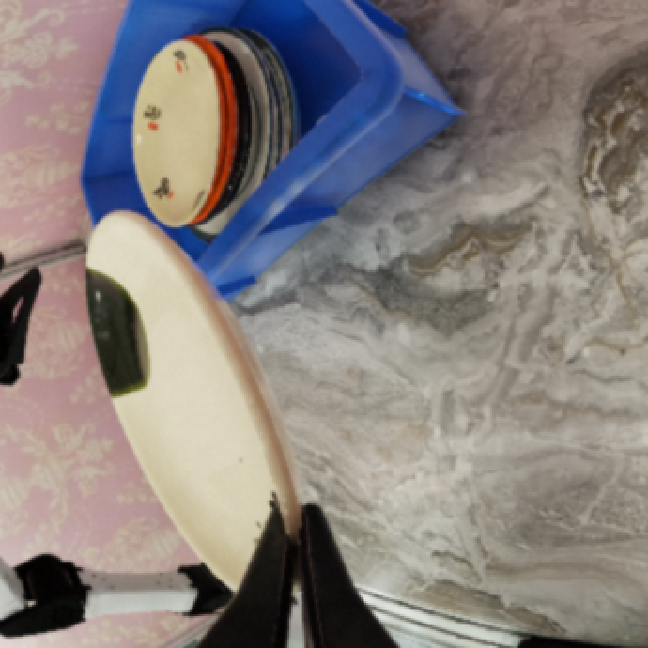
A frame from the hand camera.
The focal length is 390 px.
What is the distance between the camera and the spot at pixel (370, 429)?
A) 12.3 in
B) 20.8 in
A
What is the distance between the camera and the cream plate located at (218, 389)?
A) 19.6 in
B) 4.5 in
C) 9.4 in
B
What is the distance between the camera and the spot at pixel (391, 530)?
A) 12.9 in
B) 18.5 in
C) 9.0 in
A
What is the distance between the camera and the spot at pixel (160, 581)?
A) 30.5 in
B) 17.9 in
B
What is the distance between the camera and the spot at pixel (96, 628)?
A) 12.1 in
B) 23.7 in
B
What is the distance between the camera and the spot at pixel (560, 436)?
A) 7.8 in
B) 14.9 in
A
